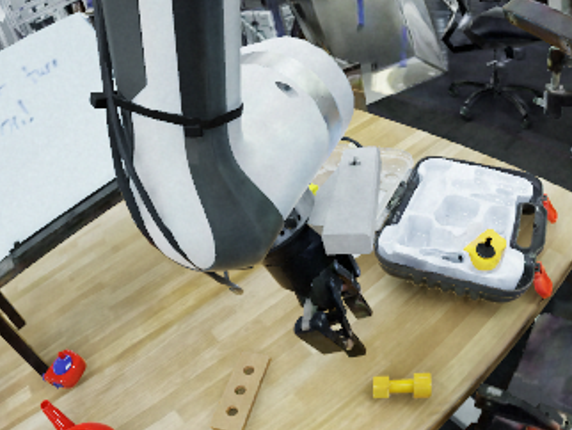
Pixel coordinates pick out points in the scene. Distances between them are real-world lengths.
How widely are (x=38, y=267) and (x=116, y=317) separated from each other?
304 millimetres

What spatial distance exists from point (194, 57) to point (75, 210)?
465 mm

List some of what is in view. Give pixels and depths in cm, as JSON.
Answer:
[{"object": "white insert", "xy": [427, 233], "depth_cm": 62.8}, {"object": "yellow toy bolt", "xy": [381, 384], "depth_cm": 45.3}, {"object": "whiteboard easel", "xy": [36, 127], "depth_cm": 55.9}, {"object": "red toy tape measure", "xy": [61, 375], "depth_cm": 53.5}, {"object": "brown flat block", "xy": [235, 384], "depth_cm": 50.4}]

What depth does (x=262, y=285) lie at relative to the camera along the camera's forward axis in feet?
2.131

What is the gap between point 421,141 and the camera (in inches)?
34.94

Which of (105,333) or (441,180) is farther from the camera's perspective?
(441,180)

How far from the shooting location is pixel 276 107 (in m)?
0.244

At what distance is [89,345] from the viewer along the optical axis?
612 millimetres

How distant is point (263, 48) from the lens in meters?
0.279

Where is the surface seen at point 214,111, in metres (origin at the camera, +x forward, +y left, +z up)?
(0.178, 0.030, 0.044)

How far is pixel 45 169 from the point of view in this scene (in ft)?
1.803

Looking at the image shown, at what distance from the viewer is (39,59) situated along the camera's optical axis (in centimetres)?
58.7

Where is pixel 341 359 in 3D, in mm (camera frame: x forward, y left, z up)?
(518, -72, -178)

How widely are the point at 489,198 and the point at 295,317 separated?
357 mm

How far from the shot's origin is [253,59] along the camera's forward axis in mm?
269

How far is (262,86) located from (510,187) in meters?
0.560

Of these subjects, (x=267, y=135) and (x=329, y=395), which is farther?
(x=329, y=395)

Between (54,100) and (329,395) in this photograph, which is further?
(54,100)
